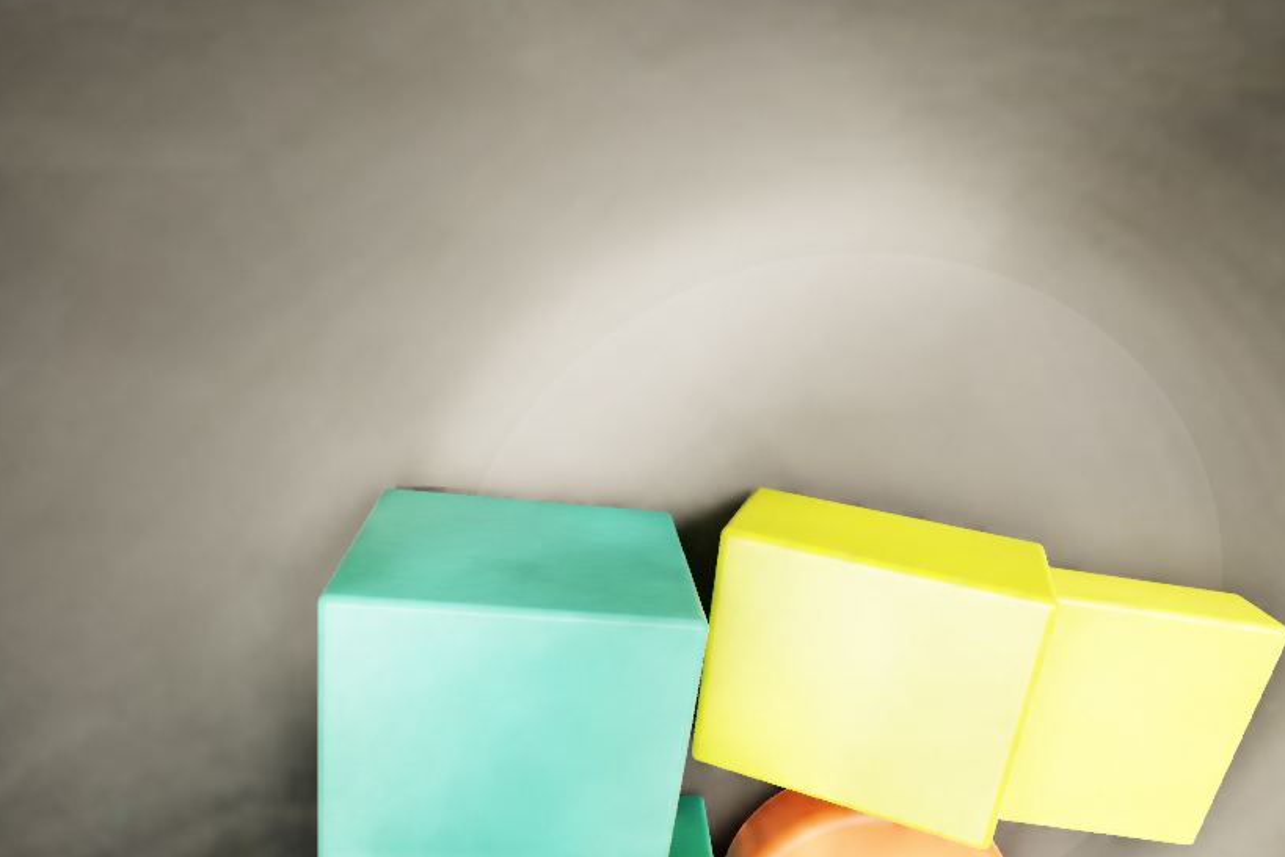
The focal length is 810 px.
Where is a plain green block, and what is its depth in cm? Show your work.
Position in the image: (532, 774)
Edge pixels: (318, 692), (696, 701)
Span in pixels = √((696 − 318)² + (701 − 692)²) = 378 px
Real span ≈ 3.1 cm
Depth = focal length × real span ÷ span in pixels = 810 × 3.1 ÷ 378 = 6.6 cm
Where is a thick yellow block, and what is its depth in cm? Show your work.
Position in the image: (931, 677)
Edge pixels: (710, 609), (1032, 703)
Span in pixels = √((1032 − 710)² + (703 − 609)²) = 335 px
Real span ≈ 2.9 cm
Depth = focal length × real span ÷ span in pixels = 810 × 2.9 ÷ 335 = 7.0 cm
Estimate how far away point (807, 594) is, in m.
0.075
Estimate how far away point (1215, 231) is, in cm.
7.8
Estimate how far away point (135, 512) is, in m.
0.071
